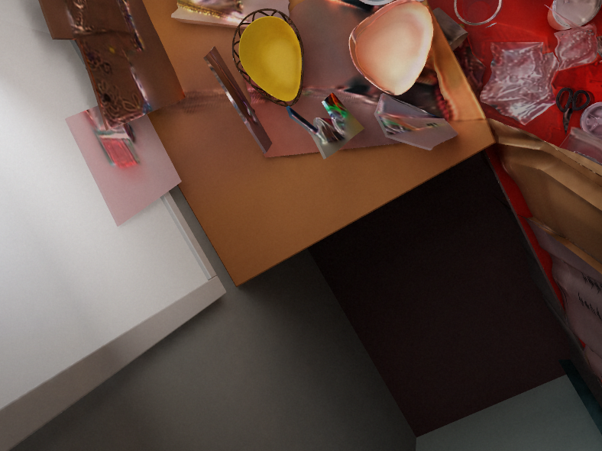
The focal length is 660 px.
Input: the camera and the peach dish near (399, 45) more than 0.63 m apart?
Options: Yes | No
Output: Yes
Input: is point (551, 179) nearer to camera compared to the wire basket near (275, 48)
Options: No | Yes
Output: Yes
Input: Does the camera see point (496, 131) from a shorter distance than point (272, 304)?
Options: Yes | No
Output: Yes
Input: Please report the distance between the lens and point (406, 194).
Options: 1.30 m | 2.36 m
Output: 2.36 m
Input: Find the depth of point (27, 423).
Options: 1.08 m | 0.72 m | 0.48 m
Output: 0.72 m
